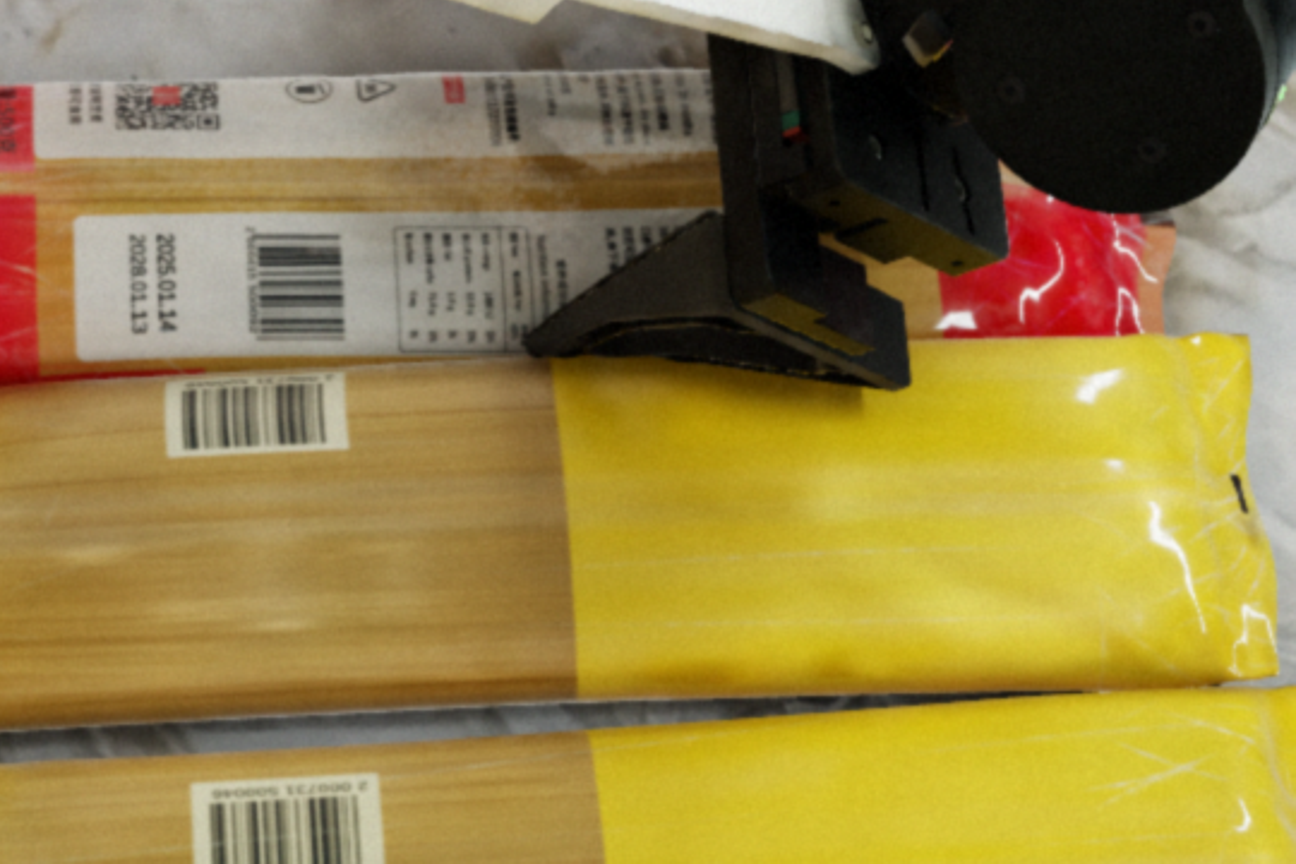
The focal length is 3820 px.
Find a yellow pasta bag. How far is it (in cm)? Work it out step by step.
Pixel: (46, 572)
Opposite edges: (555, 357), (567, 703)
Size in pixels = √((567 − 555)² + (703 − 357)²) = 346 px
Real size ≈ 7.6 cm
Depth = focal length × real size ÷ size in pixels = 3820 × 7.6 ÷ 346 = 83.9 cm
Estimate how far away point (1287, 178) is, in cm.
89.5
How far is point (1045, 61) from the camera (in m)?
0.670
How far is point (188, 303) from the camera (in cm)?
82.3
